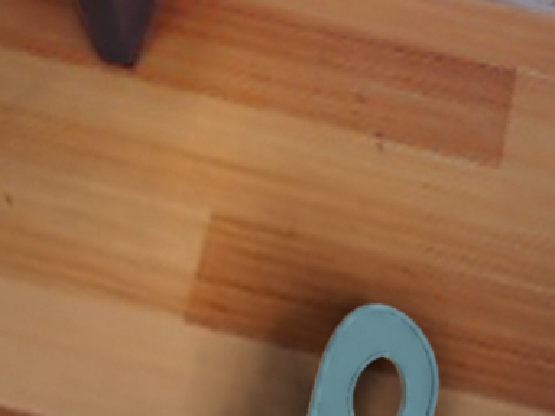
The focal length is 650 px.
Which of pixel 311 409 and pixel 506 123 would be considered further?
pixel 506 123

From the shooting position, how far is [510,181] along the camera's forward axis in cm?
18.1

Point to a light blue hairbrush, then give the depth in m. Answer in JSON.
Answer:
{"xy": [380, 322], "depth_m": 0.157}

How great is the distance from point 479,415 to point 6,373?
0.121 metres

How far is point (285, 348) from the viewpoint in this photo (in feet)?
0.550

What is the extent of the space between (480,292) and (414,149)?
0.042 m

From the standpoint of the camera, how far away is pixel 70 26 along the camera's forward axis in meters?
0.181

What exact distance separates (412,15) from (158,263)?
0.333 feet

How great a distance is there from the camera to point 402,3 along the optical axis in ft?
0.620

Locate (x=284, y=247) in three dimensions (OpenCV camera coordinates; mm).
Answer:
(2, 11, 173)

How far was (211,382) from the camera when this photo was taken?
16.5 centimetres

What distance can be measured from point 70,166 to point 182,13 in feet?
0.178

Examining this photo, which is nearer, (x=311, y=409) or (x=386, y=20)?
(x=311, y=409)

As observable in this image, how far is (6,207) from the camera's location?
0.170 metres

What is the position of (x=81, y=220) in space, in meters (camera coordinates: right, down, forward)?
(-0.052, 0.003, 0.171)

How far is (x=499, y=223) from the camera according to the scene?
7.01 inches

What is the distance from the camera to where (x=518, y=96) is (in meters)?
0.186
